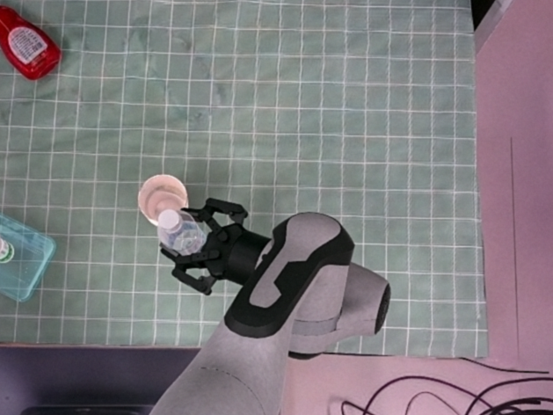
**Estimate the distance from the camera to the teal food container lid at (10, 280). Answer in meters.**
1.51

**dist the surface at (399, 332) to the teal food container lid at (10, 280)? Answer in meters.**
0.66

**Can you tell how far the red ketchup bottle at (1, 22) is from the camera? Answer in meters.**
1.60

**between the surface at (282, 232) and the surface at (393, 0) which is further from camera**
surface at (393, 0)

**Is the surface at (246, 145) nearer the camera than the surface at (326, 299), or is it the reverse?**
surface at (326, 299)

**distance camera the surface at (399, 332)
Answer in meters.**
1.56

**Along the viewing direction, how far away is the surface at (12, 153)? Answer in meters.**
1.60

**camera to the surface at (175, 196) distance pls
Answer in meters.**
1.56

